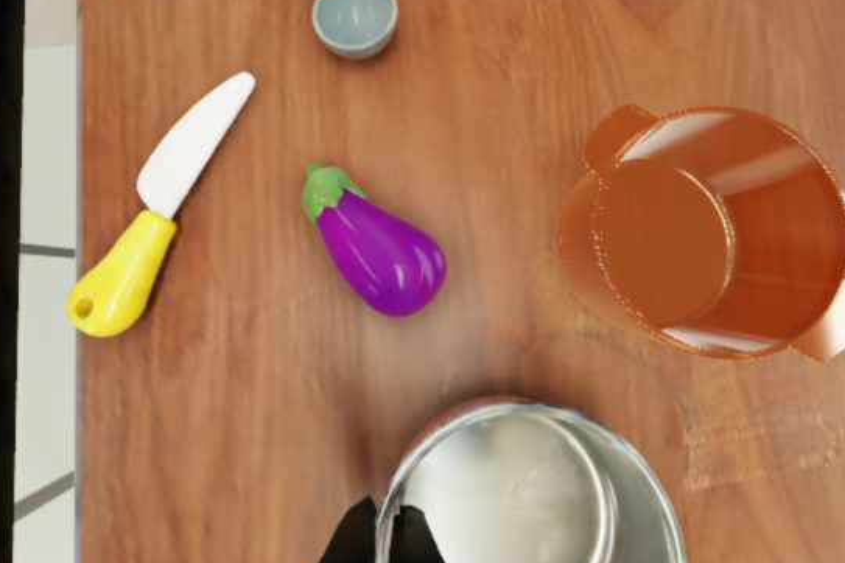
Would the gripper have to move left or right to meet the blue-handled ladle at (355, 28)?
Left.
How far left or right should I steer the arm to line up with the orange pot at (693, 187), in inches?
Right: 5.3in.
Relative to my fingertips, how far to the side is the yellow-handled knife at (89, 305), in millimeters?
Left: 124mm.
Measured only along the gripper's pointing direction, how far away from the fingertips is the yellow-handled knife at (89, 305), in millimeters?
15mm.
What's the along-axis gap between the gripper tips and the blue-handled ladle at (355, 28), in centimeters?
2.3cm.
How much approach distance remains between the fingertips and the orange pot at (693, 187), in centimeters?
2.0cm.
